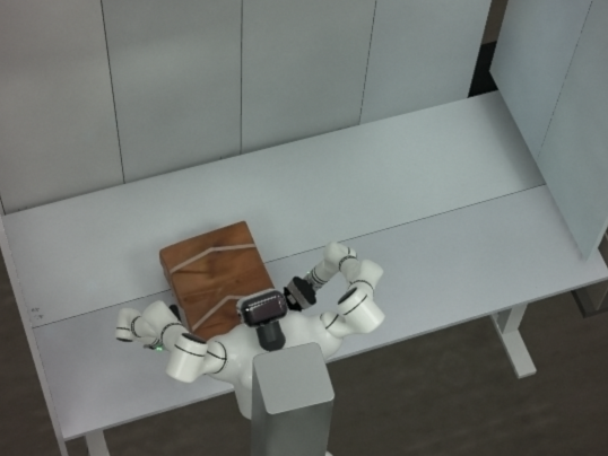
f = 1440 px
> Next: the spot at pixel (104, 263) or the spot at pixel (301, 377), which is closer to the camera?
The spot at pixel (301, 377).
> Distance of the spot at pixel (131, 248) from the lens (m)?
About 4.56 metres.
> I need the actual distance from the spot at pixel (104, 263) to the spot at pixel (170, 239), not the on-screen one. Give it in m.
About 0.22 metres.
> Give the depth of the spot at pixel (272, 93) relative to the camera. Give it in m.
About 4.50 metres.
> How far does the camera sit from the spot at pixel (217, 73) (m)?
About 4.31 metres.
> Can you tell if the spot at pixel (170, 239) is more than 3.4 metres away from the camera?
Yes.
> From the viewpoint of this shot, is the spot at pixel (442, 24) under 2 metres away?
No.
